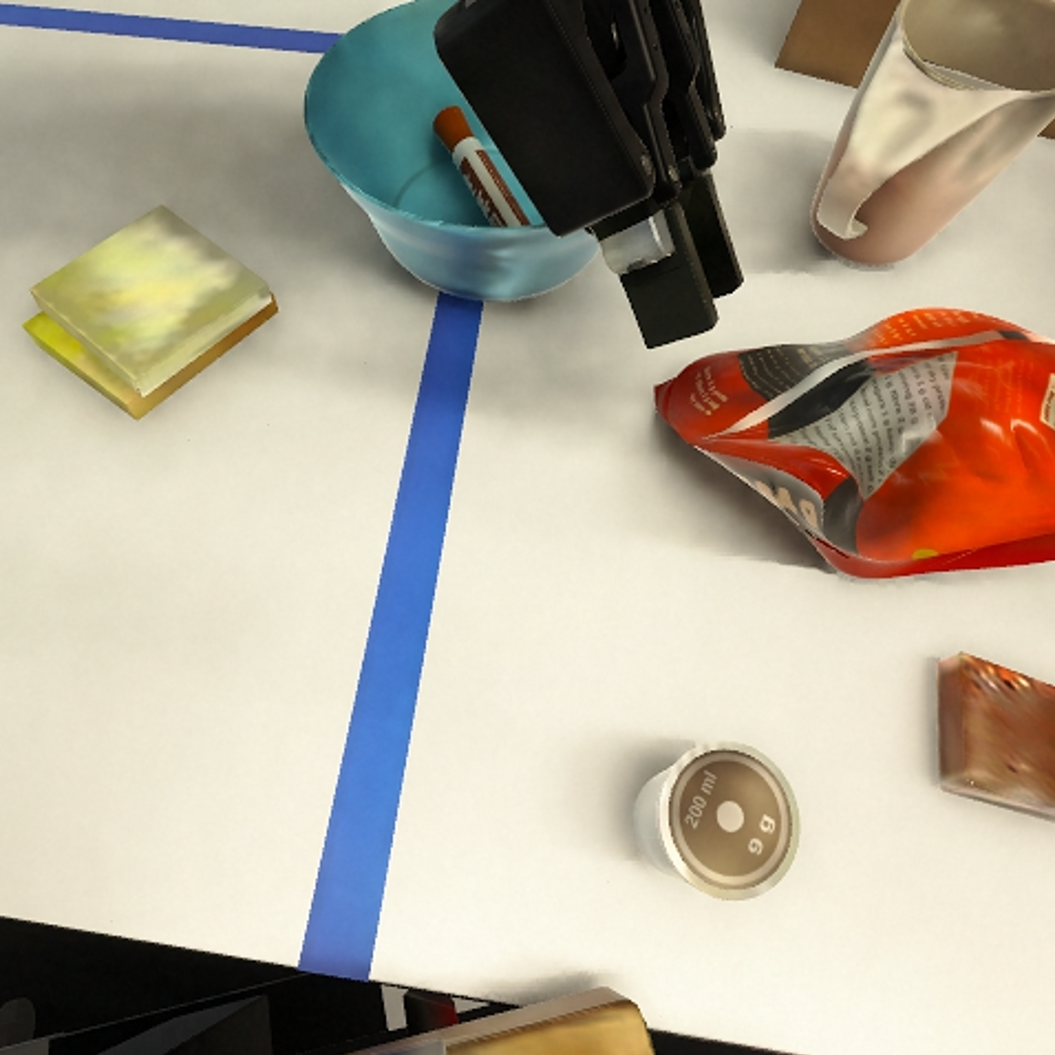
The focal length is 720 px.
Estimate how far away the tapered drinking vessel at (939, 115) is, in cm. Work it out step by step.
Real size ~ 7.6 cm
Edge pixels: (876, 52), (997, 174)
Apparent size = sqrt((997 - 876)**2 + (174 - 52)**2) = 172 px
Depth = focal length * real size / apparent size = 720 * 7.6 / 172 = 31.8 cm
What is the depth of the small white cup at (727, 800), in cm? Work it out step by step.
Real size ~ 4.6 cm
Edge pixels: (689, 882), (753, 748)
Apparent size = sqrt((753 - 689)**2 + (882 - 748)**2) = 148 px
Depth = focal length * real size / apparent size = 720 * 4.6 / 148 = 22.4 cm
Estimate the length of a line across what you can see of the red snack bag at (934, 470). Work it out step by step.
Real size ~ 10.4 cm
Edge pixels: (900, 313), (957, 571)
Apparent size = sqrt((957 - 900)**2 + (571 - 313)**2) = 264 px
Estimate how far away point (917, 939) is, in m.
0.24
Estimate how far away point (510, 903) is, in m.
0.25
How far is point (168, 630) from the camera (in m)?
0.29
